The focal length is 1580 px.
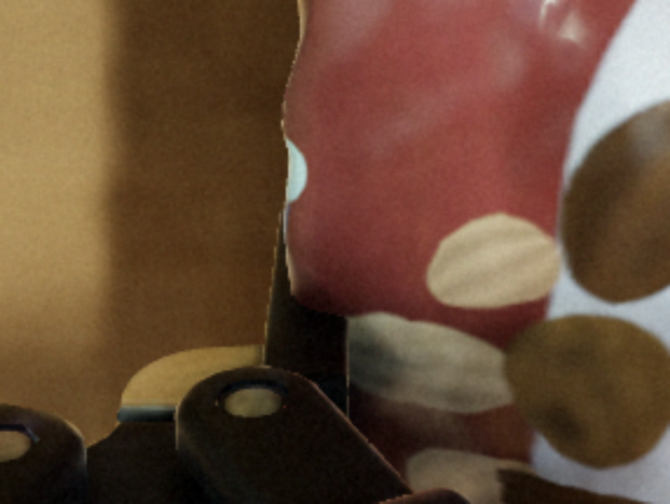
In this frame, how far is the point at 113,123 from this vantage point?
194 mm

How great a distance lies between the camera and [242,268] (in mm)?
207

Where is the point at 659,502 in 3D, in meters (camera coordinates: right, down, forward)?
(0.030, 0.023, 0.147)

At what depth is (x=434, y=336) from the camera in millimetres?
138

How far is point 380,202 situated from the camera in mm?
134

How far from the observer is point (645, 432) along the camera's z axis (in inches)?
5.62

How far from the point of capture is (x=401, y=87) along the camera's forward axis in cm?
12.9

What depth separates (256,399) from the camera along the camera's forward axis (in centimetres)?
12.1

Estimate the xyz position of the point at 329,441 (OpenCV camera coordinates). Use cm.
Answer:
(0.0, 1.4, 11.5)

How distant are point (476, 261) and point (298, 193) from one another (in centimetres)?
1.6

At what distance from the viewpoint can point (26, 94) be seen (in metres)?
0.191

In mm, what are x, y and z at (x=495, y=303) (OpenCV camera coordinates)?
(14, 4, 137)

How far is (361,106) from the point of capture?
5.11 inches
